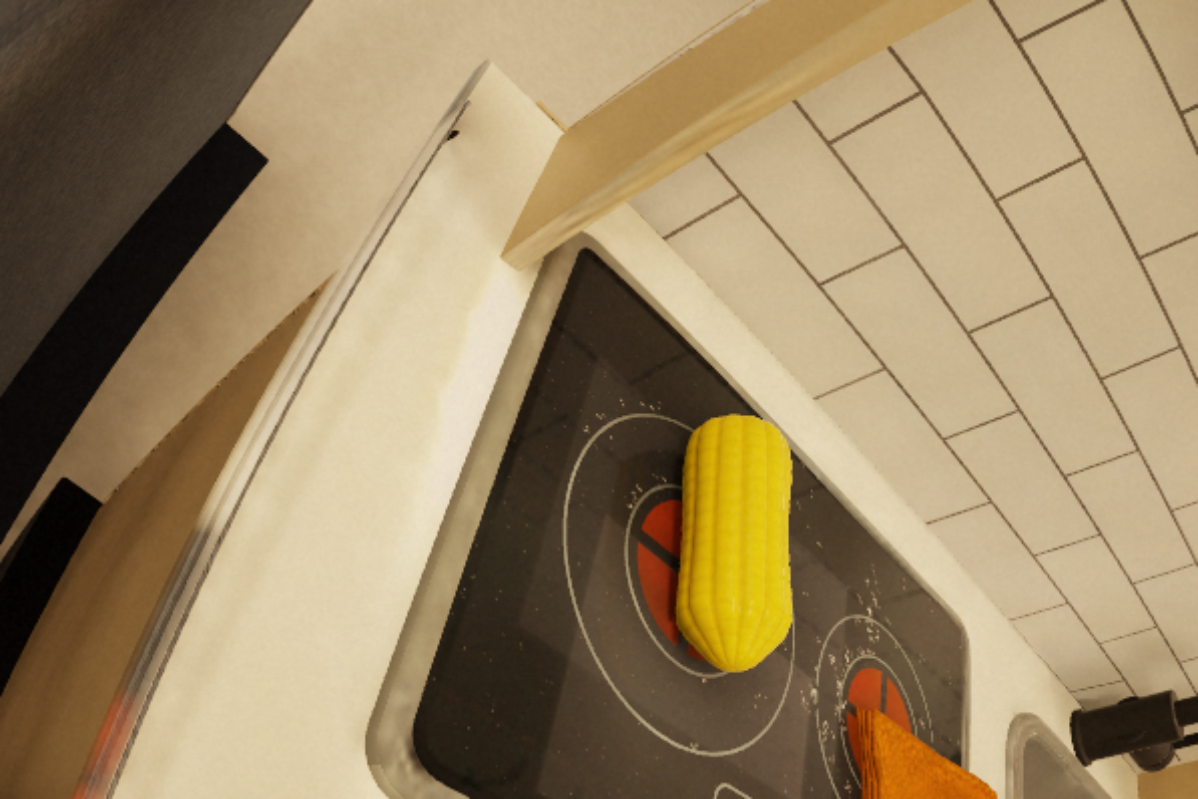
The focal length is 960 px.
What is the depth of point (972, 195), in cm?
30.9
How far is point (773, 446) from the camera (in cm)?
28.5
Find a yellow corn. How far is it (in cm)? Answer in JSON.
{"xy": [731, 533], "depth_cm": 26.6}
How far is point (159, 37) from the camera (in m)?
0.428
